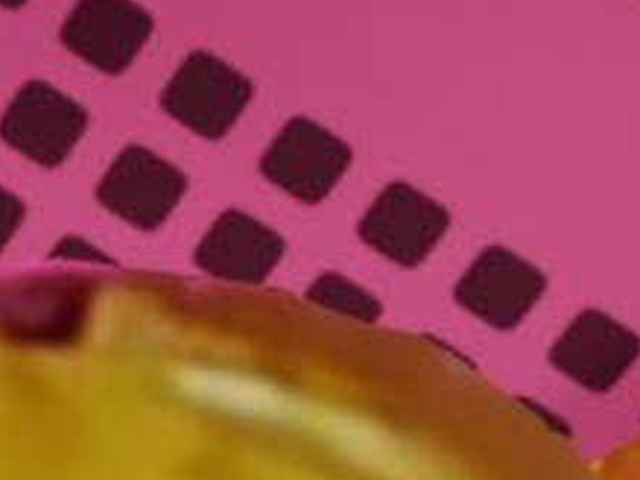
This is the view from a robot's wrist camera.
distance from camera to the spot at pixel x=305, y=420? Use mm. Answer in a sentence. The spot at pixel x=305, y=420 lies at roughly 114 mm from the camera.
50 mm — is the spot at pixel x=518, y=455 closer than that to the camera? no
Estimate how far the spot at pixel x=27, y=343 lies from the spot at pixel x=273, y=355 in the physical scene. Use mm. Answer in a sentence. A straight line from the spot at pixel x=273, y=355 to the spot at pixel x=27, y=343 would be 13 mm long.
